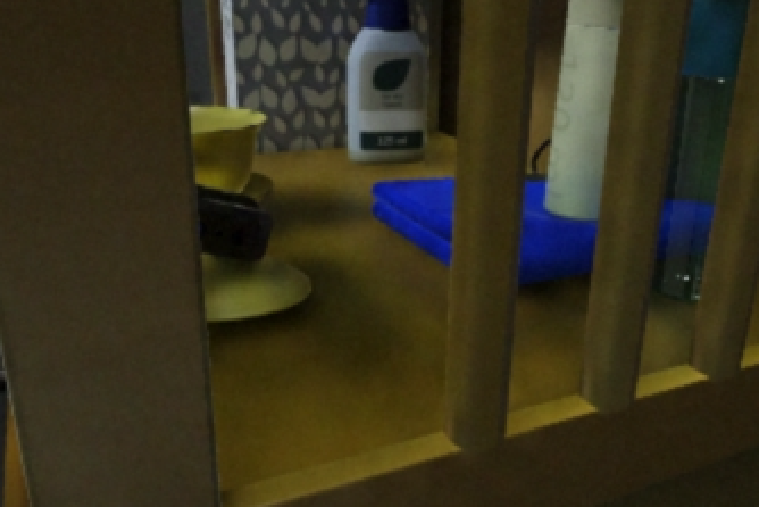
Q: Does the small white bottle near (401, 78) fit in 12 cm of space side to side? Yes or no?
A: Yes
Q: how big is the small white bottle near (401, 78) lengthwise
Measure in cm. No need to be exact. Number only.
A: 10
